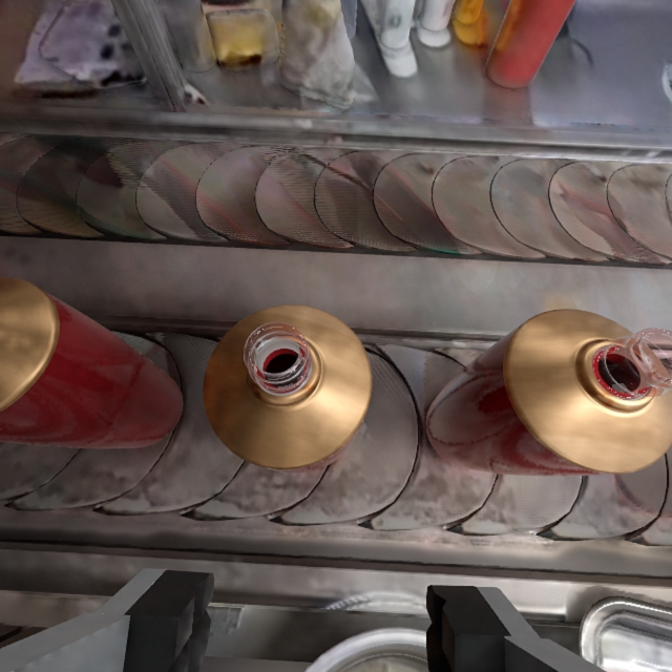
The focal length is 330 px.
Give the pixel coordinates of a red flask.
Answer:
(525, 18)

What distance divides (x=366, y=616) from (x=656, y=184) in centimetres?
62.3

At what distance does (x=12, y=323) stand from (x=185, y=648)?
166 mm

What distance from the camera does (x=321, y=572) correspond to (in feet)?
0.84

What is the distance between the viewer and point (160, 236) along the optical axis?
15.56 inches

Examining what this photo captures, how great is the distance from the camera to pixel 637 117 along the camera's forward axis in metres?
0.53

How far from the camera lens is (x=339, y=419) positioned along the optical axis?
0.460 ft

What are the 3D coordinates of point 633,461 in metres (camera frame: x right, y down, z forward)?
(0.125, 0.053, 0.138)

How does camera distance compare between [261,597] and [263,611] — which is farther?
[263,611]

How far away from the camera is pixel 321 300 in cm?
34.9

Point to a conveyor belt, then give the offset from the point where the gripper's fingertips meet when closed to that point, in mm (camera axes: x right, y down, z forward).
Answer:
[36,177], offset (-387, -267, 355)

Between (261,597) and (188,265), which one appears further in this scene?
(188,265)

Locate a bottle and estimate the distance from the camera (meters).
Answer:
(280, 363), 0.206 meters

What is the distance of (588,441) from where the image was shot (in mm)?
137

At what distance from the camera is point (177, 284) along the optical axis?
355 millimetres

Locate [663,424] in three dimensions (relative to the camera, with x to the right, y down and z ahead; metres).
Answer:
(0.139, 0.038, 0.140)

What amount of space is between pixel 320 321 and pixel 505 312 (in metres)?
0.27

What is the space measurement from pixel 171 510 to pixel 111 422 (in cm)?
12.6

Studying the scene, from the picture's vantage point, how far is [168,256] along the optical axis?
0.37 metres

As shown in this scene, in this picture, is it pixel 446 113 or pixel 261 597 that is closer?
pixel 261 597
